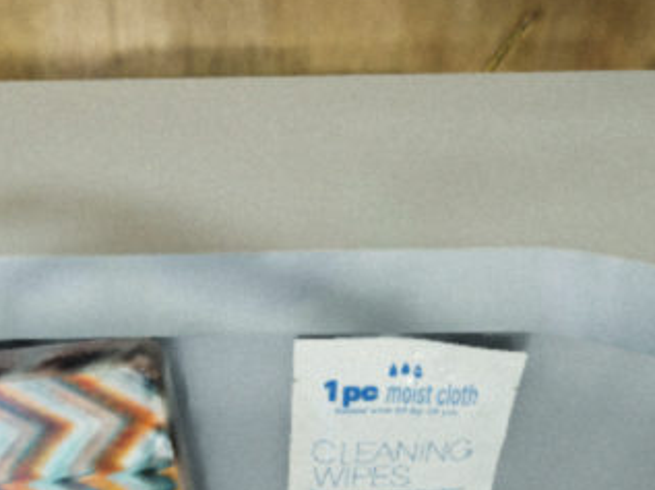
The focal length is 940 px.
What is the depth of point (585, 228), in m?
0.151
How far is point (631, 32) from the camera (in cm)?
79.4
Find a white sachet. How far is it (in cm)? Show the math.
Location: (389, 418)
Endpoints: (291, 444), (499, 453)
Size in the image = sqrt((499 - 291)**2 + (453 - 444)**2) = 208 px
True size ~ 5.8 cm
Distance from the camera = focal length * true size / size in the image = 940 * 5.8 / 208 = 26.2 cm
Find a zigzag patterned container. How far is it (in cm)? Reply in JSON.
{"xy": [46, 453], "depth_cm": 24.5}
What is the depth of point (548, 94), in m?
0.202
